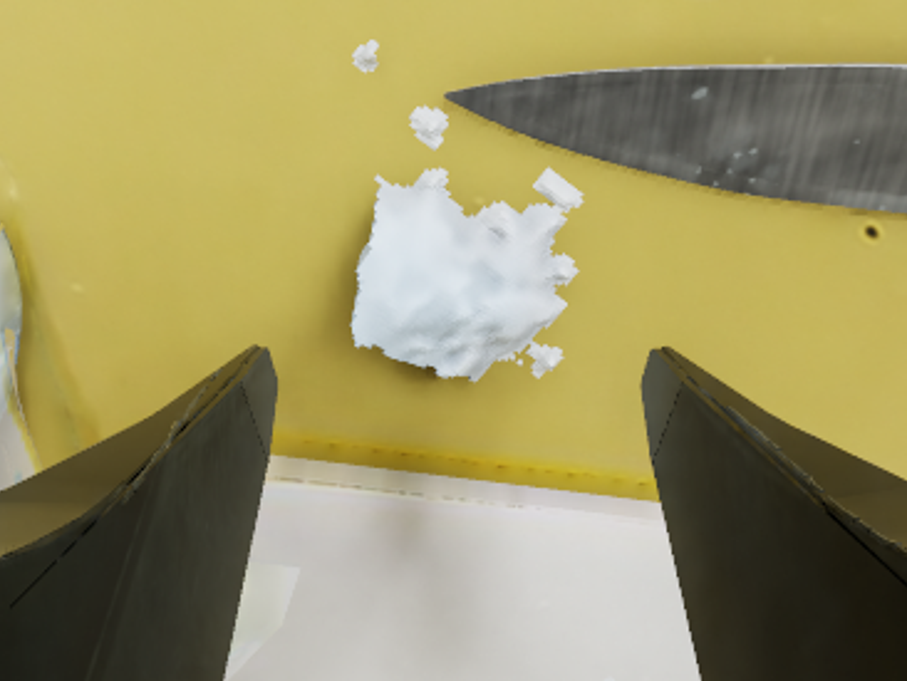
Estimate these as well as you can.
### 2 cm forward along the gripper axis — would that still leave it short of the spot at x=687, y=290?
yes

### How far do I need to slide sideways to line up with the spot at x=687, y=290? Reply in plain English.
Seen from the wrist camera, the spot at x=687, y=290 is offset from the fingertips by 4.9 cm to the right.

### How far should I advance the hand so its fingertips are level with the spot at x=142, y=53? Reply in plain English.
The forward distance from the fingertips along the tool axis to the spot at x=142, y=53 is 5.7 cm.

